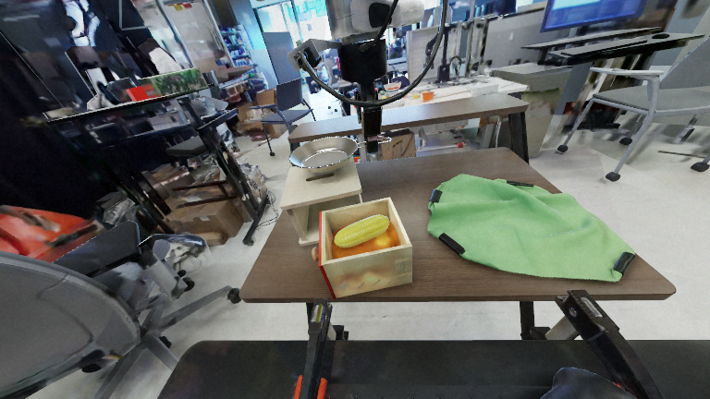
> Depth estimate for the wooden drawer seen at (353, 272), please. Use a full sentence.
The wooden drawer seen at (353, 272) lies at roughly 0.296 m from the camera.
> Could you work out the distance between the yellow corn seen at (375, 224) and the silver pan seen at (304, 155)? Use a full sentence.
The 3D distance between the yellow corn seen at (375, 224) and the silver pan seen at (304, 155) comes to 0.230 m.
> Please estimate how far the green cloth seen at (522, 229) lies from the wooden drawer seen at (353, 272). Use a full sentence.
The green cloth seen at (522, 229) and the wooden drawer seen at (353, 272) are 0.310 m apart.
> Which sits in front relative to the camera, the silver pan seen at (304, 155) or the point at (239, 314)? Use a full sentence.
Weighing the silver pan seen at (304, 155) against the point at (239, 314) for camera distance, the nearer is the silver pan seen at (304, 155).
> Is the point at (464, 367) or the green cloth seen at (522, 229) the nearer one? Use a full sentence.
In the depth comparison of the point at (464, 367) and the green cloth seen at (522, 229), the closer one is the point at (464, 367).
